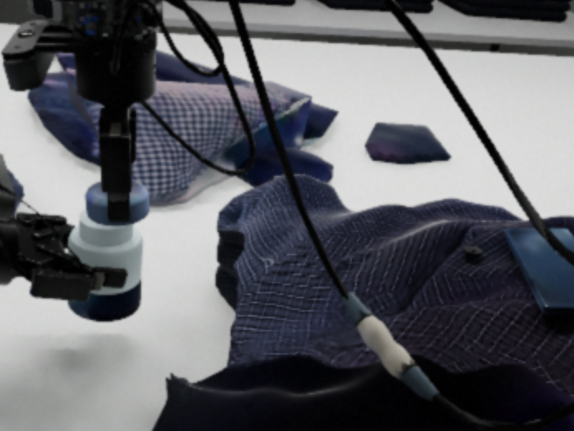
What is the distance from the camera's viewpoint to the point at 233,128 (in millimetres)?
1218

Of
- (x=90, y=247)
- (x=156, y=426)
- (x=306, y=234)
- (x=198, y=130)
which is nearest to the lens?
(x=156, y=426)

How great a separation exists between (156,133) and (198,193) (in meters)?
0.13

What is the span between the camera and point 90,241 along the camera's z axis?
0.69 m

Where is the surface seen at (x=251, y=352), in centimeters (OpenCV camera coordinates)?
(-3.7, 14.3, 67.5)

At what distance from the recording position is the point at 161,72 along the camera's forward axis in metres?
1.68

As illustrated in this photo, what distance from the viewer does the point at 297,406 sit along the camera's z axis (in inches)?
21.80

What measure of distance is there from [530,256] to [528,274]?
0.115ft

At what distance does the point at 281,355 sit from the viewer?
65.3 cm

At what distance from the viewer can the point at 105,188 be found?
1.954 ft

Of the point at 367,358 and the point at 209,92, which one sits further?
the point at 209,92

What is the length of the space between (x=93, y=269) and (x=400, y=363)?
15.98 inches

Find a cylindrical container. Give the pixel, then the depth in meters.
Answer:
[141, 196], 0.661 meters

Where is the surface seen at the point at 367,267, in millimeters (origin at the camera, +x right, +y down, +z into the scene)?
(82, 54, 677)

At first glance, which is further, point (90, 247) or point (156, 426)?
point (90, 247)

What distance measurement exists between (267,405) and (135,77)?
32.0 cm

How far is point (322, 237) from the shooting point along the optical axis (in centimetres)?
73.0

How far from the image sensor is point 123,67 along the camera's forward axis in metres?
0.57
